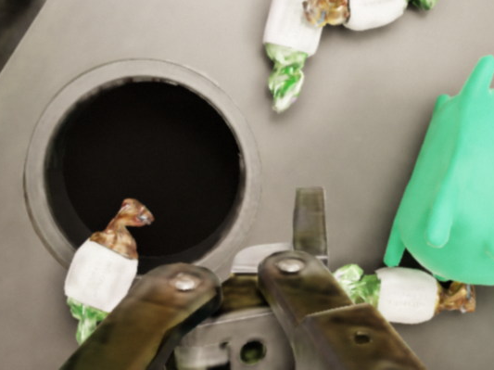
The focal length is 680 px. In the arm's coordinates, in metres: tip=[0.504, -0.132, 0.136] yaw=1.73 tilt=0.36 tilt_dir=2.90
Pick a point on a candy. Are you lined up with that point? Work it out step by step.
Candy: pixel (95, 270)
Where the gripper would land: (351, 195)
Gap right in the picture ≈ -0.093 m
Gap up in the picture ≈ -0.025 m
Picture right, in the arm's axes = (cos(yaw), sin(yaw)) = (cos(1.73), sin(1.73)) = (-0.159, 0.987)
Picture up, in the arm's axes = (-sin(yaw), cos(yaw)) = (-0.987, -0.159)
Move = gap right × picture right + gap up × picture up = -0.093 × (-0.159, 0.987) + (-0.025) × (-0.987, -0.159) = (0.039, -0.088) m
New position = tip + move = (0.504, -0.132) + (0.039, -0.088) = (0.543, -0.220) m
Length of the move = √(0.039² + (-0.088)²) = 0.096 m
Lined up (within 0.02 m)? 0.096 ≥ 0.02, so no
